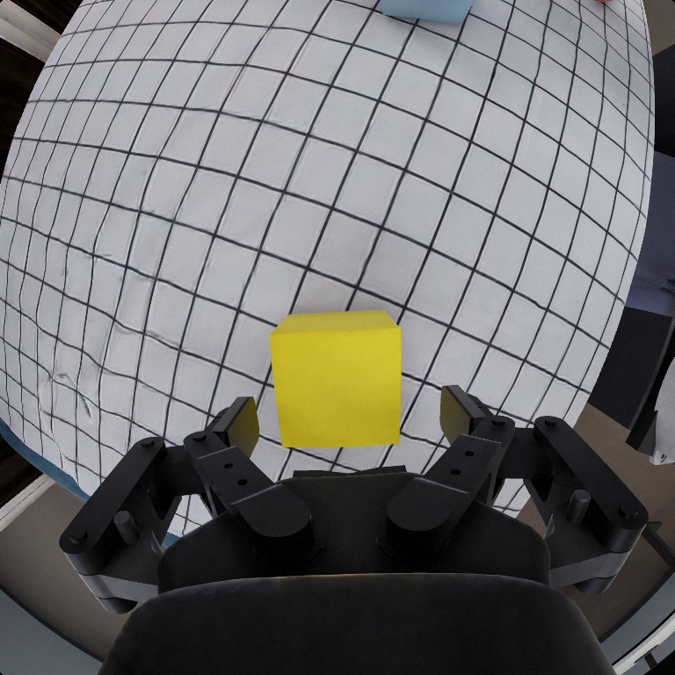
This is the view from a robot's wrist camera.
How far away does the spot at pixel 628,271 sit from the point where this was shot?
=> 223 mm
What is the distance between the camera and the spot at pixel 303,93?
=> 201 mm
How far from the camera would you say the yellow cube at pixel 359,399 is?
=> 179 mm
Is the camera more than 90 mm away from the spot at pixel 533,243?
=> Yes
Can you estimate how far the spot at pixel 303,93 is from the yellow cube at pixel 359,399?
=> 225 mm
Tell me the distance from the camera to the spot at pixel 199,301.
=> 240 mm
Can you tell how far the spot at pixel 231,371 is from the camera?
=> 251 mm
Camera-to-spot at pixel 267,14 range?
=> 181 mm
